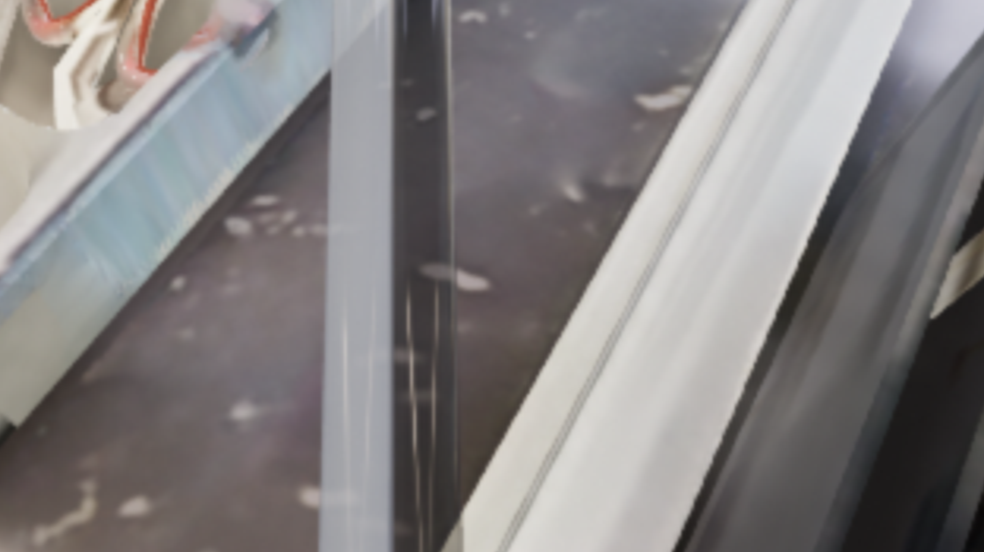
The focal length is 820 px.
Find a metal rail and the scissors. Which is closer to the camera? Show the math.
Metal rail: at (651, 405), depth ≈ 23.9 cm
Scissors: at (86, 55), depth ≈ 27.5 cm
Compare the depths: 23.9 < 27.5
Closer to the camera: metal rail
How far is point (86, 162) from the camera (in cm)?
23.7
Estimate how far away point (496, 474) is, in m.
0.25
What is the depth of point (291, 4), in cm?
27.5
